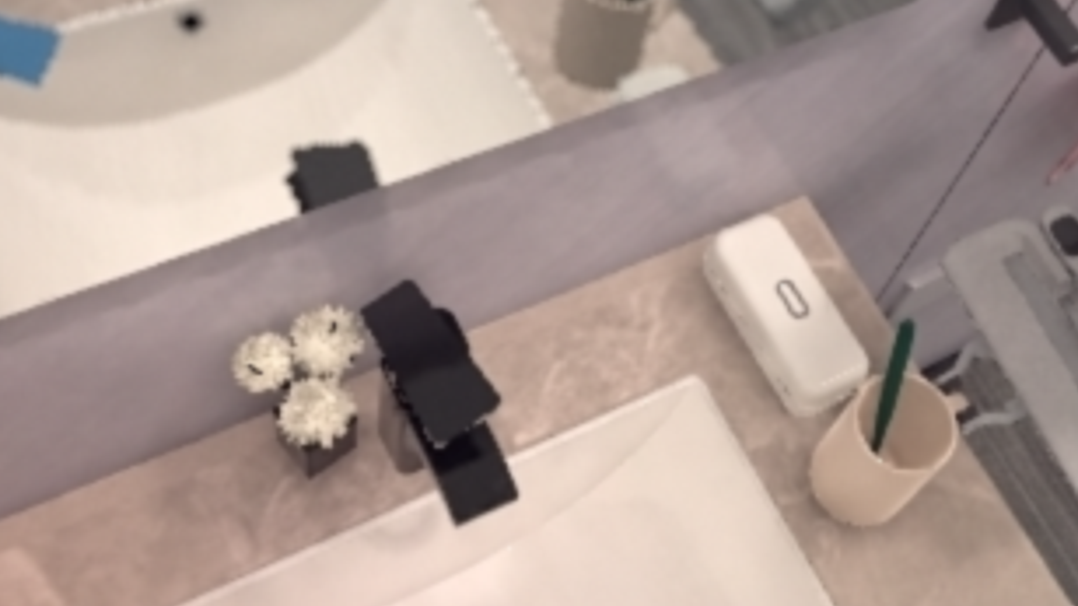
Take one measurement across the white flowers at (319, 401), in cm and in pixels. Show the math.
True size ≈ 7.2 cm
Edges: (290, 335), (336, 437)
Apparent size = sqrt((336 - 290)^2 + (437 - 335)^2) = 112 px
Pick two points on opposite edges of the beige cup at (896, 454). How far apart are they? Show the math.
True size ≈ 7.6 cm
Edges: (840, 413), (930, 479)
Apparent size = sqrt((930 - 840)^2 + (479 - 413)^2) = 112 px
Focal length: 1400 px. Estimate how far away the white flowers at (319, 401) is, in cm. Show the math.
Distance = focal length * true size / apparent size = 1400 * 7.2 / 112 = 90.0 cm
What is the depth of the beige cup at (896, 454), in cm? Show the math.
Distance = focal length * true size / apparent size = 1400 * 7.6 / 112 = 95.0 cm
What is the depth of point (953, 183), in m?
1.370
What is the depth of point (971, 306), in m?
1.008
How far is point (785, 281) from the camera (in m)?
1.072
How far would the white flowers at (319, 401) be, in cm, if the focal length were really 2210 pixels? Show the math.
Distance = focal length * true size / apparent size = 2210 * 7.2 / 112 = 142.1 cm
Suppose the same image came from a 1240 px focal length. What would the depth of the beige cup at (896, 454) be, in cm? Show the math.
Distance = focal length * true size / apparent size = 1240 * 7.6 / 112 = 84.1 cm
